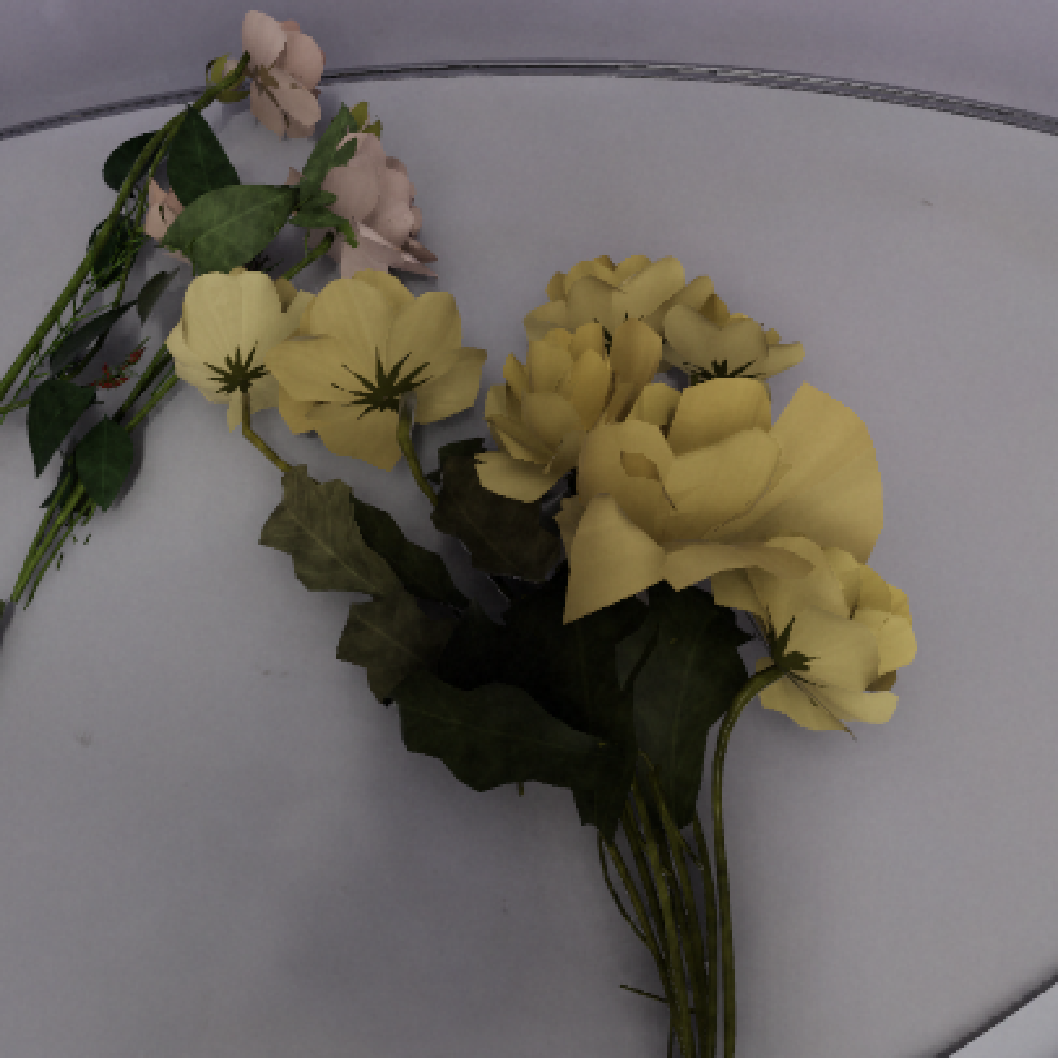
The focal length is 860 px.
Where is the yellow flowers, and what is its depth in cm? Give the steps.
Position in the image: (590, 402)
Edge pixels: (433, 758), (880, 480)
Size in pixels = √((880 - 433)² + (758 - 480)²) = 526 px
Real size ≈ 12.6 cm
Depth = focal length · real size / size in pixels = 860 · 12.6 / 526 = 20.6 cm
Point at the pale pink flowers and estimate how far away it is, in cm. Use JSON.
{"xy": [332, 199], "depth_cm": 29.0}
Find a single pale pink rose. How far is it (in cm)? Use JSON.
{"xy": [128, 165], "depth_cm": 33.6}
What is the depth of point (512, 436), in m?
0.23
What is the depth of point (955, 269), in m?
0.33
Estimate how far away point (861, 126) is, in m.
0.38
